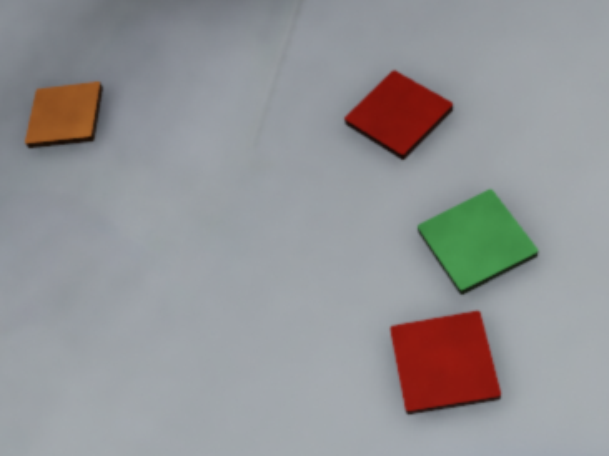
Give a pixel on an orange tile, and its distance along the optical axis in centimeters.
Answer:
(50,120), 29.2 centimeters

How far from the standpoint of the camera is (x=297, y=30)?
11.77 inches

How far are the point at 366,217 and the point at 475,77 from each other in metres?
0.061

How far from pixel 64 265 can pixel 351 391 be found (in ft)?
0.333

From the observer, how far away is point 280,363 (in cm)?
23.4

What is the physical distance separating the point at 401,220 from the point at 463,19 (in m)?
0.081

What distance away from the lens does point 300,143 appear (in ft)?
0.894

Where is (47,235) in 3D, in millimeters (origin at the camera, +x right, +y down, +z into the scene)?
(-84, 2, 271)

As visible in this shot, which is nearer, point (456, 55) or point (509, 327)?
point (509, 327)

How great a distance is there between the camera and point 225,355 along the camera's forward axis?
0.780 feet

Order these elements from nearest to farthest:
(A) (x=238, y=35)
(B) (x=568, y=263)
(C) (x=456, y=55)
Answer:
1. (B) (x=568, y=263)
2. (C) (x=456, y=55)
3. (A) (x=238, y=35)

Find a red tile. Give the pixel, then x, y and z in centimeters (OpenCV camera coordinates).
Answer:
(446, 346), at (3.8, 3.2, 22.5)

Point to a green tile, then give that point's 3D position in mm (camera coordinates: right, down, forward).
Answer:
(485, 242), at (51, 4, 239)

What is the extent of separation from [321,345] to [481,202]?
0.205 feet

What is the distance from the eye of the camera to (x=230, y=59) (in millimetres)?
297

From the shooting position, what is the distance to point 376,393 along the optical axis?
0.737ft

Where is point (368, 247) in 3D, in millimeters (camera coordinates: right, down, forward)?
(19, 6, 248)

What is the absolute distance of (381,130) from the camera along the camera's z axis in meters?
0.266

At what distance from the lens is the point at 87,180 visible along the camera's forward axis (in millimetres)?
280

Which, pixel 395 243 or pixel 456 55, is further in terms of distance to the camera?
pixel 456 55
